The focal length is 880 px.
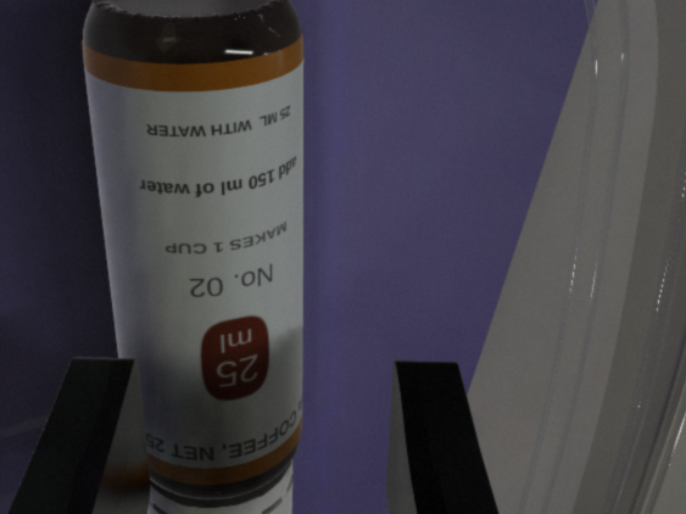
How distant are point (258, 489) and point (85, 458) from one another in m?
0.041

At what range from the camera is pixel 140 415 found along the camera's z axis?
10.1cm

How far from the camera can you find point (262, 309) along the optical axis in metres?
0.103

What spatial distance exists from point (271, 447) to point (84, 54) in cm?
5.4

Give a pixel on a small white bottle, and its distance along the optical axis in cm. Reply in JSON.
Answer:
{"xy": [169, 224], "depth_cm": 9.4}

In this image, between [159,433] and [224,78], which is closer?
[224,78]

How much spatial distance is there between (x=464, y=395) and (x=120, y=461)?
1.42 inches

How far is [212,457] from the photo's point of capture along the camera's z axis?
0.361 ft

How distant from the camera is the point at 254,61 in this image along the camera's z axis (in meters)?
0.088

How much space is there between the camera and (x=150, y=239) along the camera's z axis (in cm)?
9.6

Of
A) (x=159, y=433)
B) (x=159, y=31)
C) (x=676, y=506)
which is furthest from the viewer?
(x=676, y=506)

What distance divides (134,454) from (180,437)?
0.040ft

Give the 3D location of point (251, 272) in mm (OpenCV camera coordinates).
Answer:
(-10, 2, 99)

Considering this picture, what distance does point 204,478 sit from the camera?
112mm

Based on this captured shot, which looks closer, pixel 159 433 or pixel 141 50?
pixel 141 50

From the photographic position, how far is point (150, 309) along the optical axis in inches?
3.96

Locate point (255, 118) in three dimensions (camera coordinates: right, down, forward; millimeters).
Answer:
(-9, -14, 91)

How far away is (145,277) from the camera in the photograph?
0.323 feet
